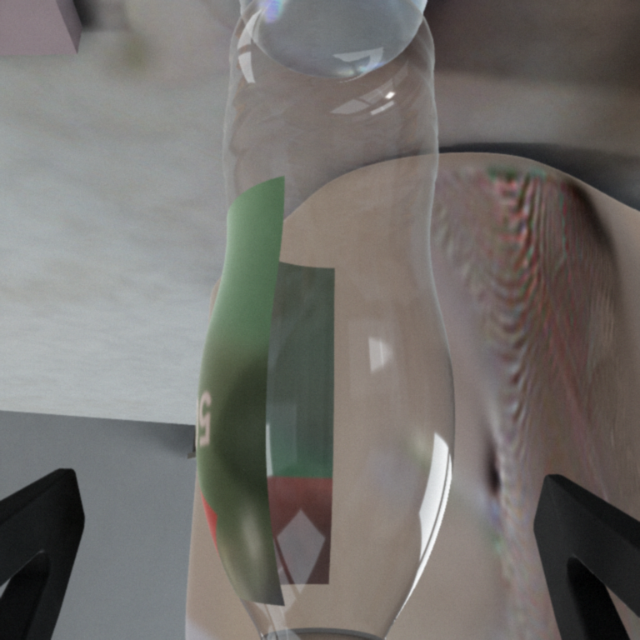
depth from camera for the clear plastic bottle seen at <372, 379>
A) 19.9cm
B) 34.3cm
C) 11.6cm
C)
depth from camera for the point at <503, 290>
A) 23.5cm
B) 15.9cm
A)
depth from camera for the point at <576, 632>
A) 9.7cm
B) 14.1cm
A)
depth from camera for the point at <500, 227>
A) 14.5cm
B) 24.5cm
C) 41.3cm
B)
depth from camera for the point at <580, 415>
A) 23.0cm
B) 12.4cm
A)
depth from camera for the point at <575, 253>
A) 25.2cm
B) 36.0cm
A)
